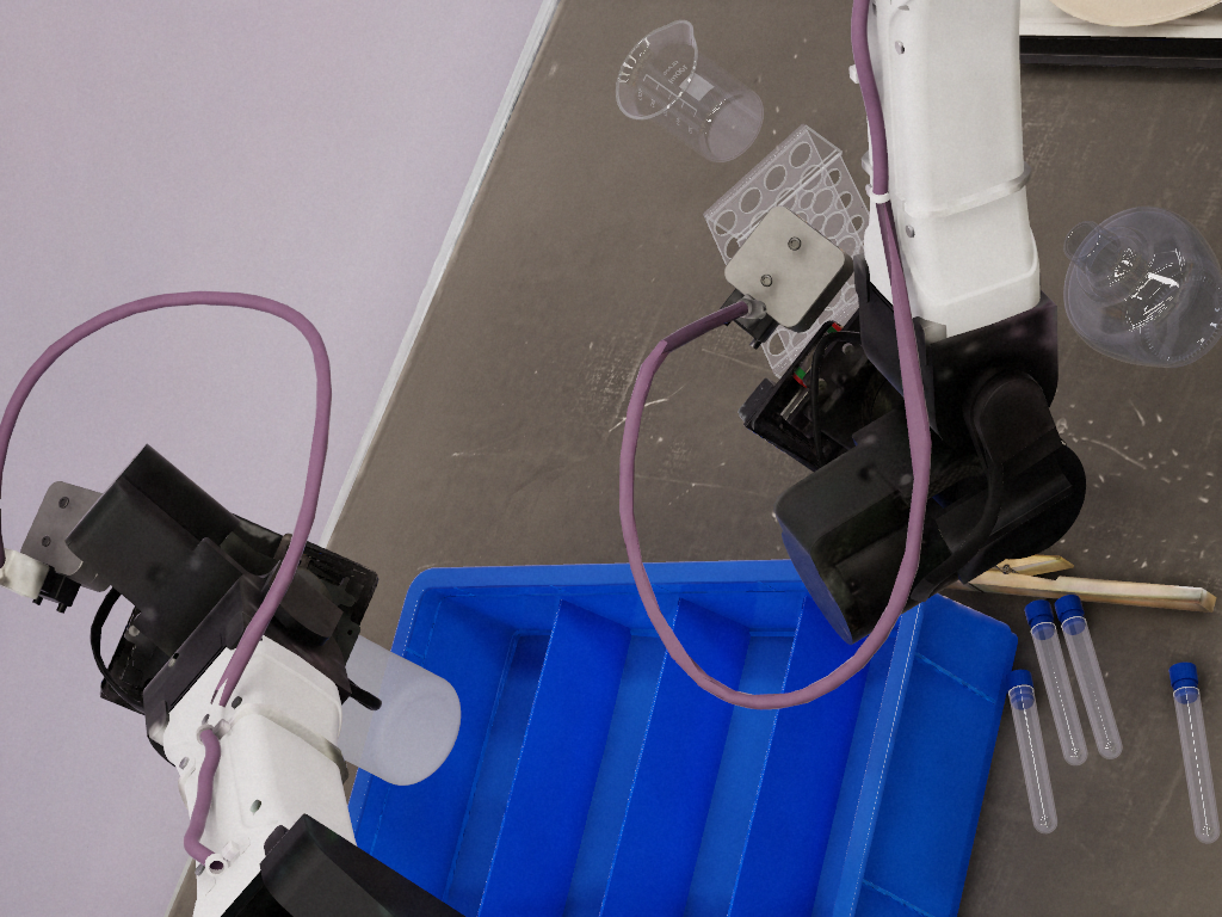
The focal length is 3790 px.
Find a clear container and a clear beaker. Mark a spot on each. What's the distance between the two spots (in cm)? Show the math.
Clear container: at (1141, 270), depth ≈ 177.4 cm
Clear beaker: at (724, 121), depth ≈ 206.5 cm
Difference across the image ≈ 21.0 cm
Depth difference = 206.5 − 177.4 = 29.1 cm
Total distance = √(difference across the image² + depth difference²) = √(21.0² + 29.1²) = 35.9 cm
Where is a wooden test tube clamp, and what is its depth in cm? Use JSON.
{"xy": [1019, 576], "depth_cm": 181.9}
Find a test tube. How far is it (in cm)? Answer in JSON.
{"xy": [1100, 722], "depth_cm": 175.2}
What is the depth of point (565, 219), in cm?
216.6
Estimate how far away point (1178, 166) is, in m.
1.87
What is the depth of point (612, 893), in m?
1.84
